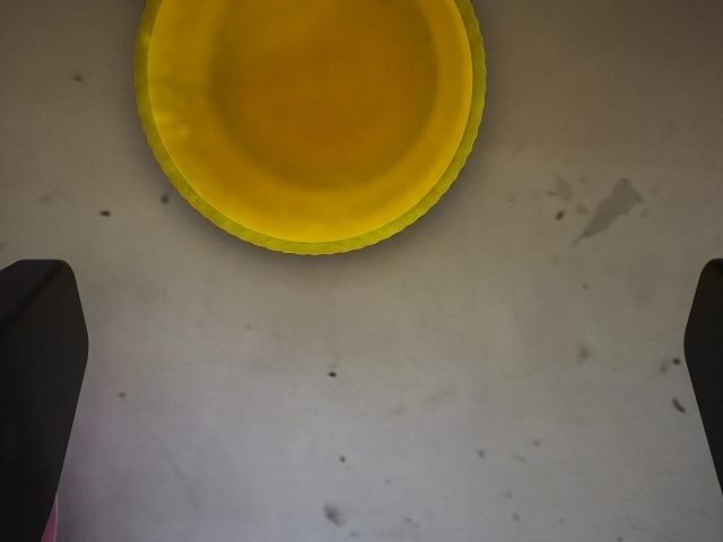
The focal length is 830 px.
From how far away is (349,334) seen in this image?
0.575 ft

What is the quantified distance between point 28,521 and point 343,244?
0.09m

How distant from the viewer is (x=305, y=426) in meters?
0.17

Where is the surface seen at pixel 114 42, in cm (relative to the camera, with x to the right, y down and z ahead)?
(-5.3, -5.0, 17.9)

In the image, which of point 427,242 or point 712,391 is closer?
point 712,391

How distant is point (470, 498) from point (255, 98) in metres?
0.09

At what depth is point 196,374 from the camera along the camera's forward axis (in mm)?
174

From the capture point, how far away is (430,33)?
0.528 feet

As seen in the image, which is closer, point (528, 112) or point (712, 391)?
point (712, 391)

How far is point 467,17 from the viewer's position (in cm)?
13.4

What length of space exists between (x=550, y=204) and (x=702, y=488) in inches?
2.65

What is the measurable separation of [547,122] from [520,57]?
0.02 metres

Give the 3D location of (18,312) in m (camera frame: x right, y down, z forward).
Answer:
(-0.025, 0.003, 0.061)

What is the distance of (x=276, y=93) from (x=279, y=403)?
65 millimetres

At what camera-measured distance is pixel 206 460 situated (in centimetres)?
17.3

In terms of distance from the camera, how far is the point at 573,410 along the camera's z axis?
0.17 meters

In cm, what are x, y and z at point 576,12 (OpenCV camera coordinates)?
(4.7, -5.6, 18.1)

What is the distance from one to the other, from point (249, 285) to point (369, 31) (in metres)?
0.06

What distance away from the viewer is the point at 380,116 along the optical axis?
0.558 ft

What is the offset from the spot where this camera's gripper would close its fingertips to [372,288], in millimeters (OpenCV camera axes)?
(0, 0, 100)

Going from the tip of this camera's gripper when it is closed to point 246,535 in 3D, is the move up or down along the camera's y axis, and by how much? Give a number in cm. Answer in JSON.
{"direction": "down", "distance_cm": 5.1}

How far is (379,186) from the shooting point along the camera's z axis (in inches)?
6.50

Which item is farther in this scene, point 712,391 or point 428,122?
point 428,122

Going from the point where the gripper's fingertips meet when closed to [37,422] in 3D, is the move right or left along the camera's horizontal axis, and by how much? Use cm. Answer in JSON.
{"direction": "left", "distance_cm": 2.8}

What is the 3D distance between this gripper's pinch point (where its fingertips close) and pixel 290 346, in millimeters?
102
